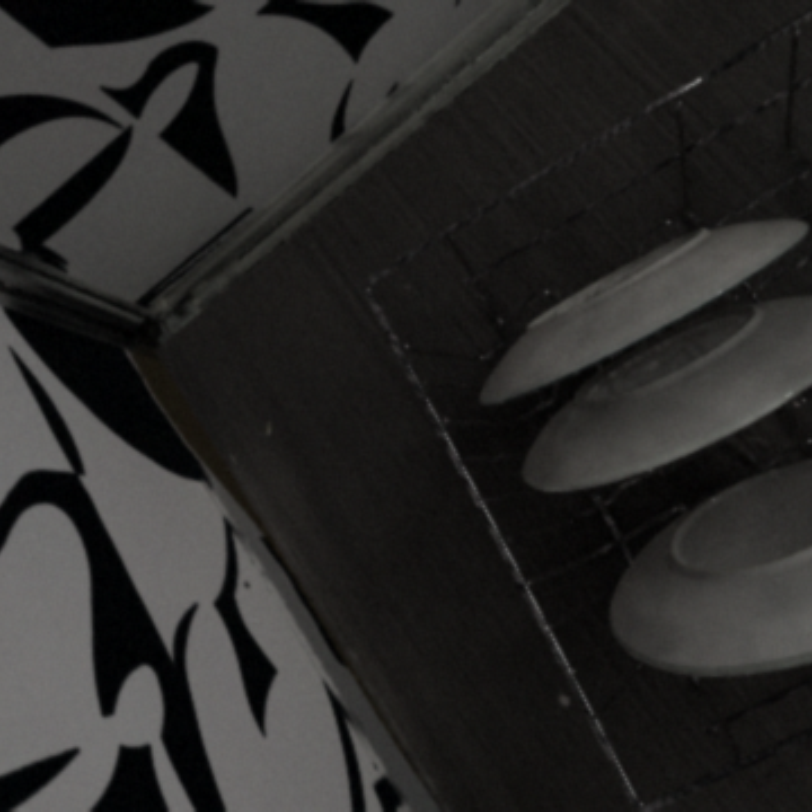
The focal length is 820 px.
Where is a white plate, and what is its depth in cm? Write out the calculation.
Pixel: (684, 262)
Edge pixels: (485, 383), (790, 219)
Size in the image = √((790 − 485)² + (383 − 219)²) = 346 px
True size ≈ 17.8 cm
Depth = focal length × true size ÷ size in the image = 820 × 17.8 ÷ 346 = 42.2 cm
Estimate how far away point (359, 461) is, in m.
0.61
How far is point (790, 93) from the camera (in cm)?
49.7
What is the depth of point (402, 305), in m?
0.62
